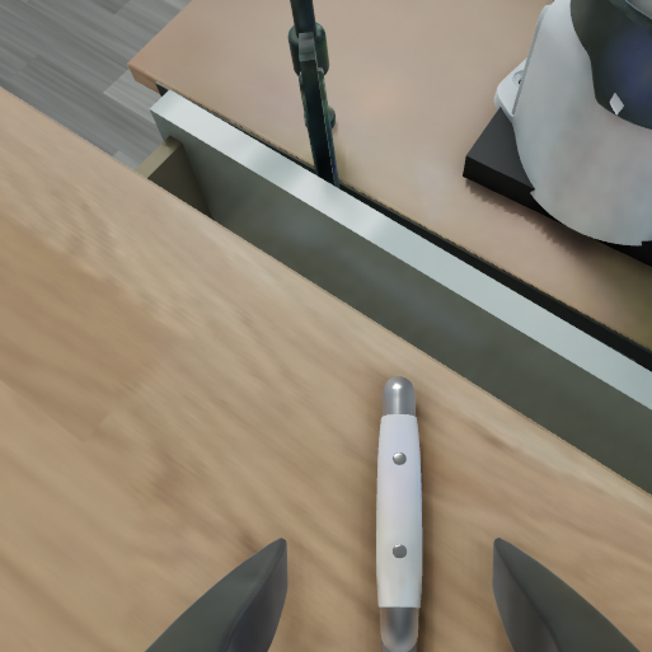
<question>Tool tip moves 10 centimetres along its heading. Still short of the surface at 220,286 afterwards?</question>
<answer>No.</answer>
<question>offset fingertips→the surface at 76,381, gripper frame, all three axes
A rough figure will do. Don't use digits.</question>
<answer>Eleven centimetres left, five centimetres up, five centimetres forward.</answer>
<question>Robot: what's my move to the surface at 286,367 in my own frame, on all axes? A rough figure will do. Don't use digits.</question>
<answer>Four centimetres left, five centimetres up, five centimetres forward.</answer>
